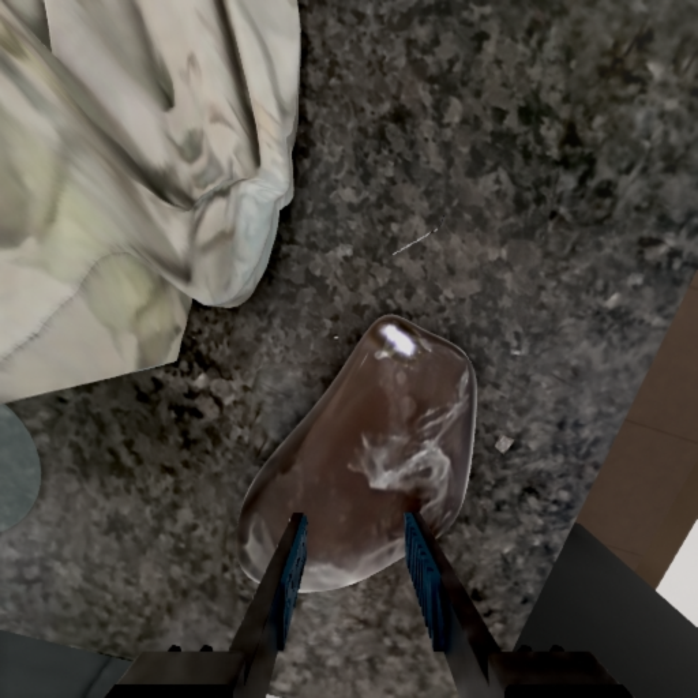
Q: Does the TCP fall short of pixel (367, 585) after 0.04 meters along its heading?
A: Yes
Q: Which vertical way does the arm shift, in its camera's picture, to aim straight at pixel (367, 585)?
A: Down
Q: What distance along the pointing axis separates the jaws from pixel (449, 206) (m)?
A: 0.011 meters
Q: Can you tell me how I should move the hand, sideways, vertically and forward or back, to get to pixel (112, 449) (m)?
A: 0.201 meters left / 0.027 meters up / 0.061 meters forward
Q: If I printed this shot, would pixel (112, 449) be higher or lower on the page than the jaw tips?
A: Higher
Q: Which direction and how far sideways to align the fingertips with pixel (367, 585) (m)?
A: 0.012 meters right
